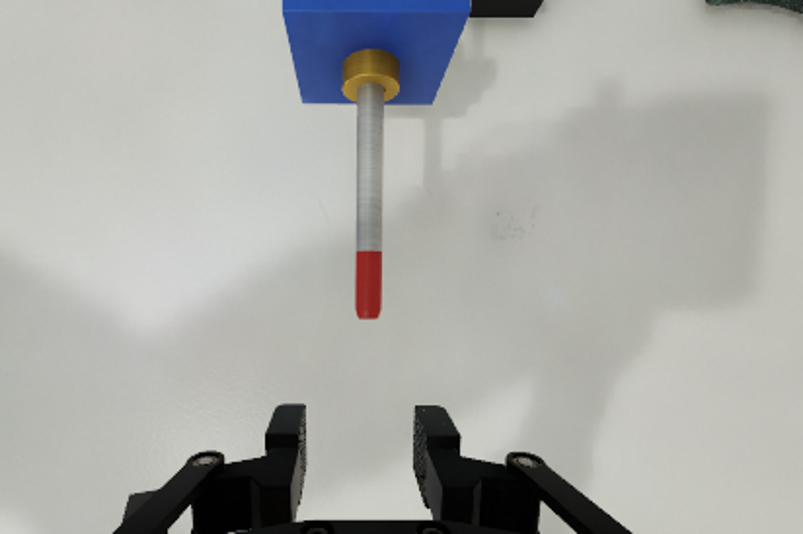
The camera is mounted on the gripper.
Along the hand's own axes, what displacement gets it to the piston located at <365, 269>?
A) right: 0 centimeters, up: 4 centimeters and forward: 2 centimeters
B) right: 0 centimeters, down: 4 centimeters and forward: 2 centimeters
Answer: A) right: 0 centimeters, up: 4 centimeters and forward: 2 centimeters
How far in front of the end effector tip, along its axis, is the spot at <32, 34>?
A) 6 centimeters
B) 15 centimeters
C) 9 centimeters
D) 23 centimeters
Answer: B) 15 centimeters
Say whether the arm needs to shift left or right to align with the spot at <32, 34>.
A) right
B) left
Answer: B) left
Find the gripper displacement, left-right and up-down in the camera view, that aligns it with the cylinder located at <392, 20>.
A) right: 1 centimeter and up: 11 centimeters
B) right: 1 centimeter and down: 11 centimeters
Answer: A) right: 1 centimeter and up: 11 centimeters
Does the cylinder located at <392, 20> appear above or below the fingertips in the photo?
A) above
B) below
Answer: A) above
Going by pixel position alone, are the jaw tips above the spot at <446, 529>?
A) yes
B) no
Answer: A) yes
